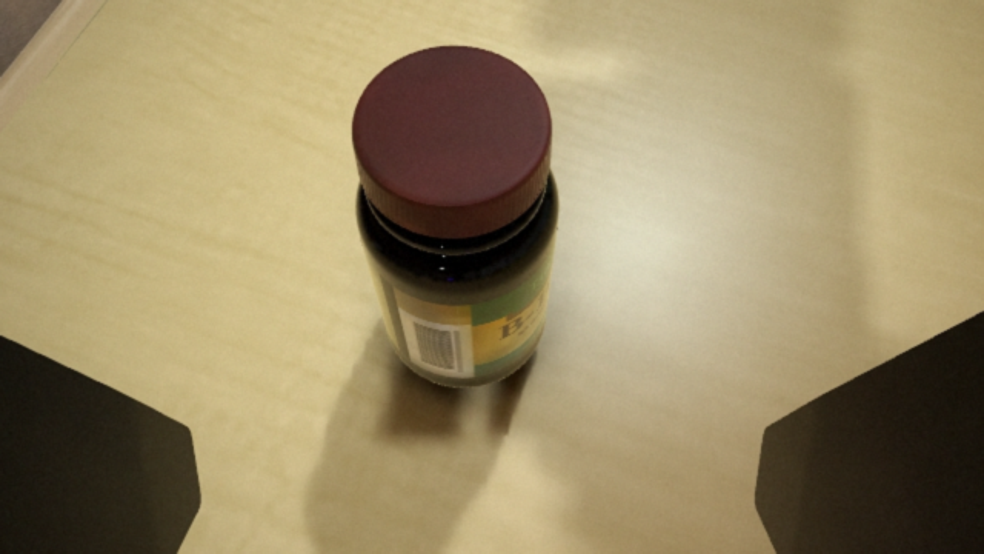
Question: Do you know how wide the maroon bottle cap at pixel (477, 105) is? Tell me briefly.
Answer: Approximately 3.9 centimeters.

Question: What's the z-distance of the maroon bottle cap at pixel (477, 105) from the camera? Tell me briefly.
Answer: Approximately 17.0 centimeters.

